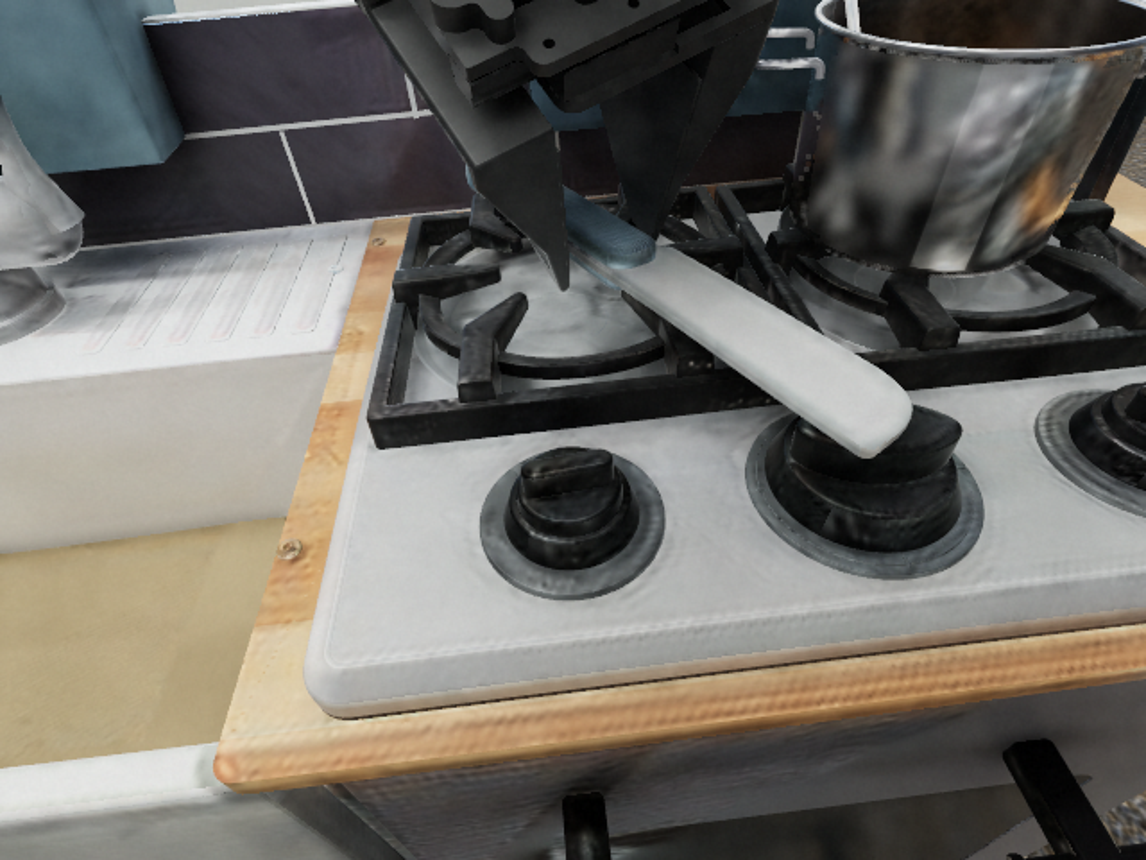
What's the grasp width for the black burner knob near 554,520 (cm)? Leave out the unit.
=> 3.4
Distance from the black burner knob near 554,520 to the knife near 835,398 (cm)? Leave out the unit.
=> 7.4
